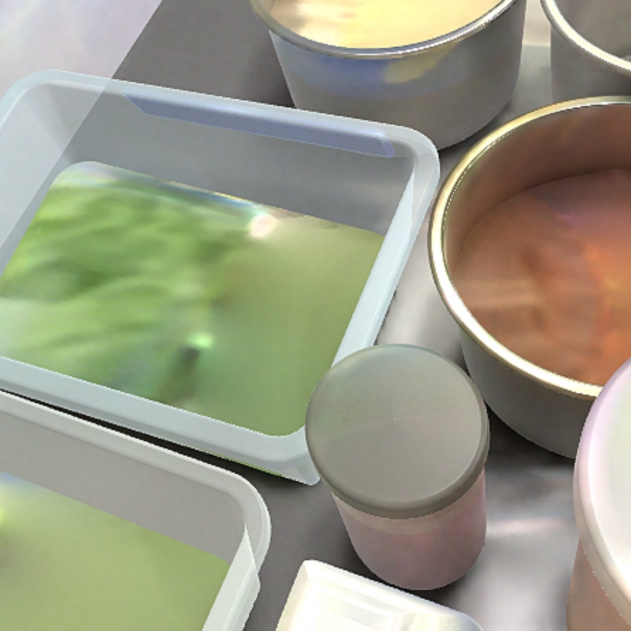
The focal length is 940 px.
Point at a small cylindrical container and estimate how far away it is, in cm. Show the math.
Position in the image: (389, 454)
Edges: (314, 466), (483, 466)
Size in the image = 483 − 314 = 169 px
Real size ≈ 5.8 cm
Distance = focal length × real size ÷ size in the image = 940 × 5.8 ÷ 169 = 32.3 cm
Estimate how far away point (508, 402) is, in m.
0.410
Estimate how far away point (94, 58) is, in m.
0.919
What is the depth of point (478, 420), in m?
0.328
